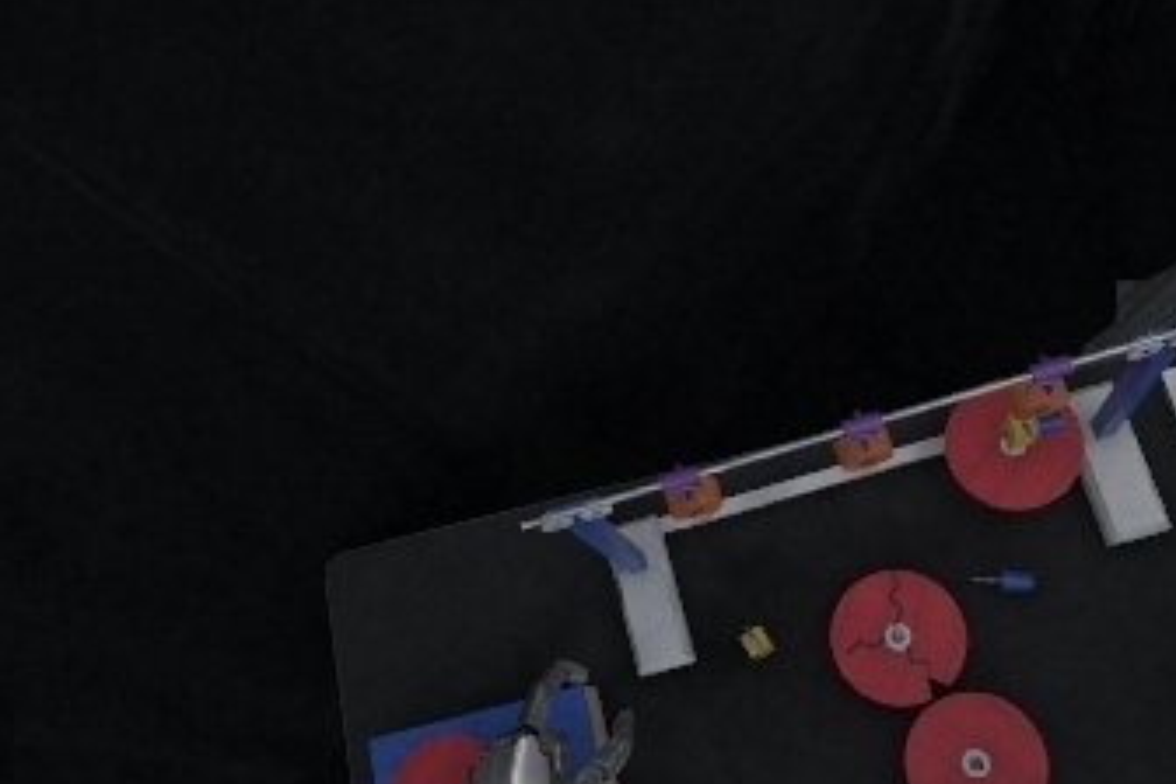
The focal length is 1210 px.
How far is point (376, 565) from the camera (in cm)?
129.5
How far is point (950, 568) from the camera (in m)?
1.18
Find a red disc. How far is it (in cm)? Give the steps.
Pixel: (978, 736)
Edges: (907, 764), (1046, 764)
Apparent span = 1046 - 907 = 139 px
Actual span ~ 12.1 cm
Distance from the camera = focal length * actual span / apparent span = 1210 * 12.1 / 139 = 105.3 cm
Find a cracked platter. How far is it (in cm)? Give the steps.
Pixel: (925, 649)
Edges: (830, 638), (965, 638)
Apparent span = 965 - 830 = 135 px
Actual span ~ 12.3 cm
Distance from the camera = focal length * actual span / apparent span = 1210 * 12.3 / 135 = 110.2 cm
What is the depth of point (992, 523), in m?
1.19
